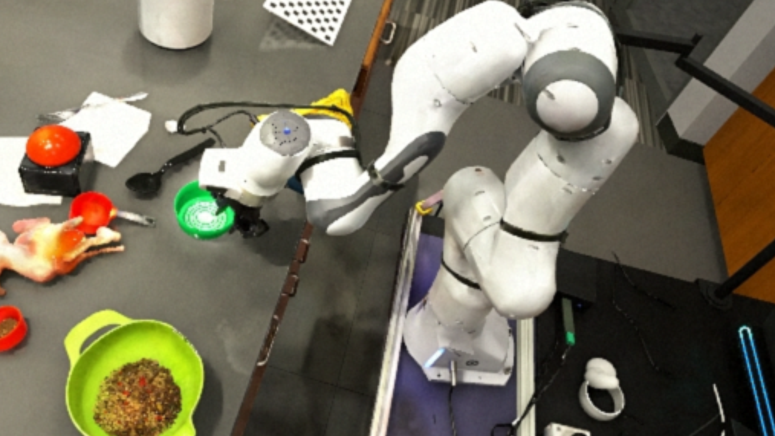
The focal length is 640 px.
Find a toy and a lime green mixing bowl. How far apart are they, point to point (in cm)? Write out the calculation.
Toy: at (40, 260), depth ≈ 106.2 cm
Lime green mixing bowl: at (147, 340), depth ≈ 102.0 cm
Offset in the image plane ≈ 22.6 cm
Depth offset = 106.2 − 102.0 = 4.2 cm
Straight-line distance = √(offset in the image plane² + depth offset²) = √(22.6² + 4.2²) = 23.0 cm
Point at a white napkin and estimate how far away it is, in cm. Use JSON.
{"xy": [113, 124], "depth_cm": 133.7}
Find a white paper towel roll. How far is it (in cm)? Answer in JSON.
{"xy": [173, 25], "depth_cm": 145.6}
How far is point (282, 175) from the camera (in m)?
0.921
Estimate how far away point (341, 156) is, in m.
0.946
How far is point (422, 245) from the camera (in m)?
1.389
